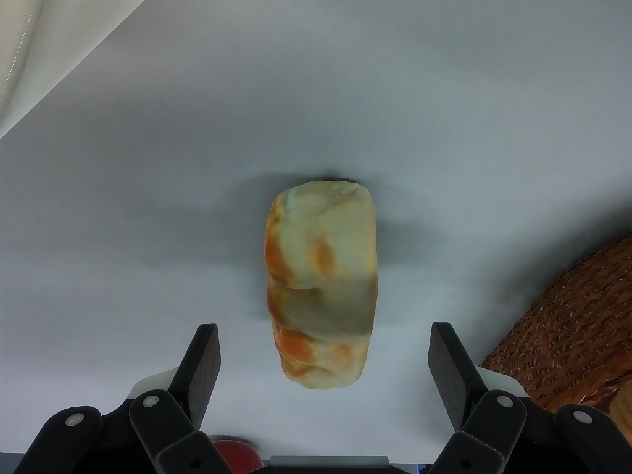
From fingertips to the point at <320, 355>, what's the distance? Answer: Around 2.3 centimetres, I'd say.
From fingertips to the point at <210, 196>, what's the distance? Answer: Around 8.3 centimetres, I'd say.
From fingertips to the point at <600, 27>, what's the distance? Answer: Around 15.5 centimetres, I'd say.
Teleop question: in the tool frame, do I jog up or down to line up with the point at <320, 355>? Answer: Move down.
